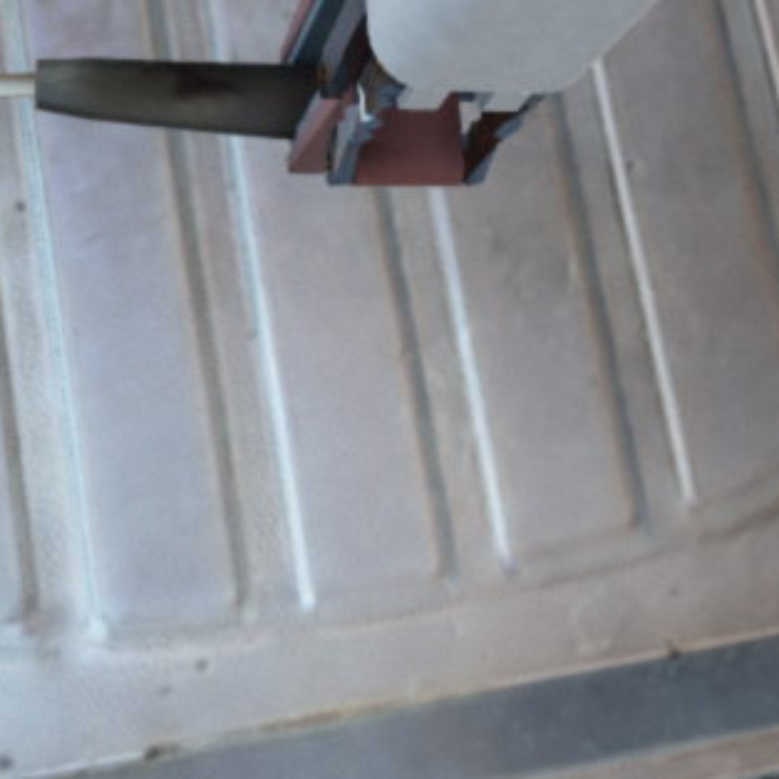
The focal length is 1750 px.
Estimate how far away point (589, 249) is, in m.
0.494
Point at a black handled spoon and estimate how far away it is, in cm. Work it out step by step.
Position in the image: (102, 88)
Edges: (109, 123), (112, 59)
Apparent size = √((112 - 109)² + (123 - 59)²) = 64 px
Real size ≈ 1.4 cm
Distance from the camera = focal length × real size / apparent size = 1750 × 1.4 / 64 = 38.3 cm
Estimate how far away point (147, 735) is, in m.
0.442
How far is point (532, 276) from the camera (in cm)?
48.9
